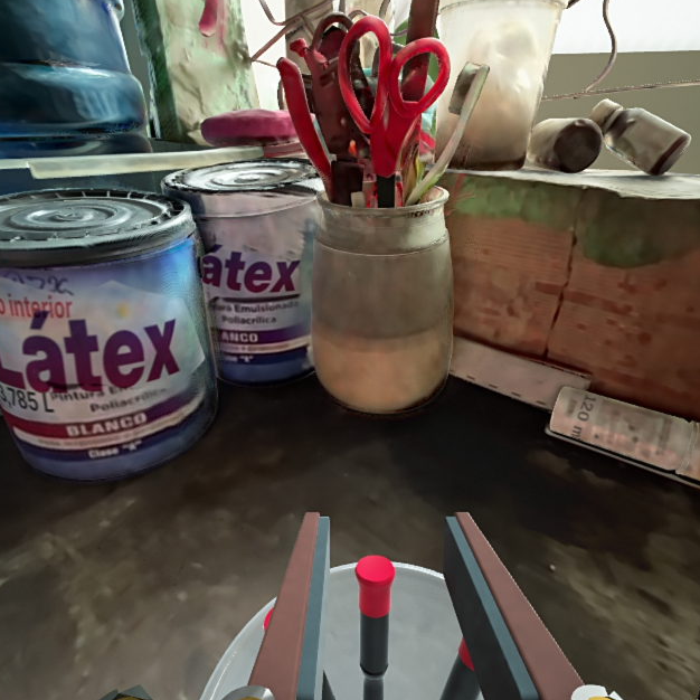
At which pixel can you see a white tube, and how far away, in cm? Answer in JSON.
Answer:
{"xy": [577, 412], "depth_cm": 37.2}

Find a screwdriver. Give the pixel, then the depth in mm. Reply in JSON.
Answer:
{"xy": [377, 627], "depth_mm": 155}

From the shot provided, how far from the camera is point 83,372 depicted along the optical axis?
0.303 m

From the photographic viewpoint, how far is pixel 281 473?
1.192 ft

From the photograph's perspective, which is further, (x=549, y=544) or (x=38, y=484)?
(x=38, y=484)

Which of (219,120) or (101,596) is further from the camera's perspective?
(219,120)

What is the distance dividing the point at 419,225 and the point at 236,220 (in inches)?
6.22

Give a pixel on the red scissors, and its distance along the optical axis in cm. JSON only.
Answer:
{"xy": [395, 134], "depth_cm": 29.5}

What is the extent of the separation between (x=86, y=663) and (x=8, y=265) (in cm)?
23.2

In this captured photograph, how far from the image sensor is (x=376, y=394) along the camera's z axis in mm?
399

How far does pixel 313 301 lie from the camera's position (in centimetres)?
39.5

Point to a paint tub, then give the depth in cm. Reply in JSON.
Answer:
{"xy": [130, 399], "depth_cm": 32.7}

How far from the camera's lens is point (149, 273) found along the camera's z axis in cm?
30.3

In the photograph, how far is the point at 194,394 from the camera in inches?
14.70

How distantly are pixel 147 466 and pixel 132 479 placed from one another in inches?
0.55

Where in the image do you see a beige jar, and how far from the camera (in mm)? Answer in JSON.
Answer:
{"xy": [382, 347], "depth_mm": 369}

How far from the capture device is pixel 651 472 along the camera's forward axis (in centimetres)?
35.4

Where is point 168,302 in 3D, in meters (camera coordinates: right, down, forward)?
(-0.134, -0.035, 0.323)

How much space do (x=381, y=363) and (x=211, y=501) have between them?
175mm

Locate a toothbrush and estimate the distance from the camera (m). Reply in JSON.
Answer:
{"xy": [462, 95], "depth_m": 0.319}

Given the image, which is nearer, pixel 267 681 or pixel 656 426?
pixel 267 681

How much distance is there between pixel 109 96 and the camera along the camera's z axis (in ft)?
1.383

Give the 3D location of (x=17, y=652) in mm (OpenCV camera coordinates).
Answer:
(-184, 168, 241)
